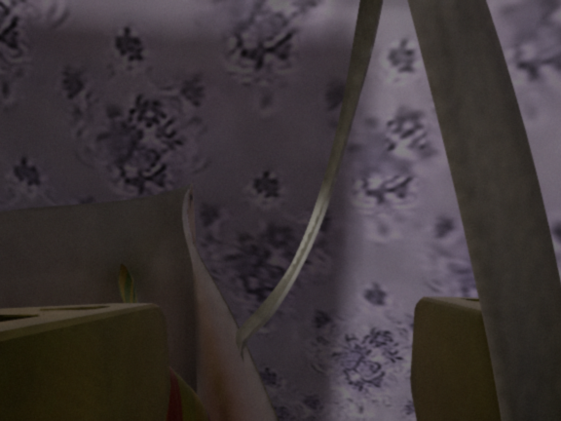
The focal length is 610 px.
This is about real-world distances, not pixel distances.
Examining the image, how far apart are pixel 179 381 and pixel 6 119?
18.3 centimetres

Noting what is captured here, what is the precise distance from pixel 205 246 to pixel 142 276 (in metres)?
0.135

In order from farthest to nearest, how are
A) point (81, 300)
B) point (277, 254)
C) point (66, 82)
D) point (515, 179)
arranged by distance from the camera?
point (277, 254) → point (66, 82) → point (81, 300) → point (515, 179)

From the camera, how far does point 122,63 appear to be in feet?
0.871

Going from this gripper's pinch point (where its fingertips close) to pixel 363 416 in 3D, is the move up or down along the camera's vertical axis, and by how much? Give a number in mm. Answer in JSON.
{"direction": "down", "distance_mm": 108}

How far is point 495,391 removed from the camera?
0.146 feet

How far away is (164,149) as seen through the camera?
28.5cm

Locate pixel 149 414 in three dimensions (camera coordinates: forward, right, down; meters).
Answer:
(0.070, -0.015, 0.023)

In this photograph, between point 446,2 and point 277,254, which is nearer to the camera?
point 446,2

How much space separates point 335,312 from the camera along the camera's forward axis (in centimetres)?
32.7

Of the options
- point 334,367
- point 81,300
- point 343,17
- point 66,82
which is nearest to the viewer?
point 81,300

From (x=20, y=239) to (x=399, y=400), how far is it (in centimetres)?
26.3

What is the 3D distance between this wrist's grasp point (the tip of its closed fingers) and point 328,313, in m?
0.254

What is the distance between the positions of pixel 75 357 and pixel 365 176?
0.793 ft

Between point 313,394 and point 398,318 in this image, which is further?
point 313,394

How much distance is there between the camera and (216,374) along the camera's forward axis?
0.159m

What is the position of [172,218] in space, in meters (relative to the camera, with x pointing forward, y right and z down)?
(0.171, -0.030, 0.002)

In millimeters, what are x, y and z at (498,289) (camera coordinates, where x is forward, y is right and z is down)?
(26, 9, 3)

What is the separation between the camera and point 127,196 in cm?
30.0

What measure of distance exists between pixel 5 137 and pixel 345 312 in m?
0.190

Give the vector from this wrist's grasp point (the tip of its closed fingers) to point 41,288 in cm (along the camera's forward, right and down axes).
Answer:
(9.1, -6.6, 0.3)

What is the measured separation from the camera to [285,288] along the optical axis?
0.115 m

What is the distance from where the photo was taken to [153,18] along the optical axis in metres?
0.254

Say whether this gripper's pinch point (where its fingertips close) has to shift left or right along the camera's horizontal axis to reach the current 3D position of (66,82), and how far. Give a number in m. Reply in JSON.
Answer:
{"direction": "left", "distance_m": 0.095}

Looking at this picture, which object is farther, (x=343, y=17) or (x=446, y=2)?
(x=343, y=17)

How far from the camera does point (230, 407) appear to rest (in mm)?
146

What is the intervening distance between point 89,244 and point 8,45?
0.144m
